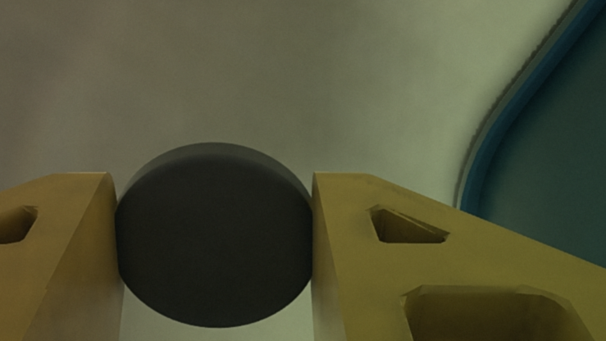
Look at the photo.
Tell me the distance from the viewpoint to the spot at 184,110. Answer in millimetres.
About 196 millimeters.
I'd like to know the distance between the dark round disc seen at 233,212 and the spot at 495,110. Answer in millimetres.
About 118 millimeters.
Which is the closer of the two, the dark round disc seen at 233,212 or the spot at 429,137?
The dark round disc seen at 233,212.
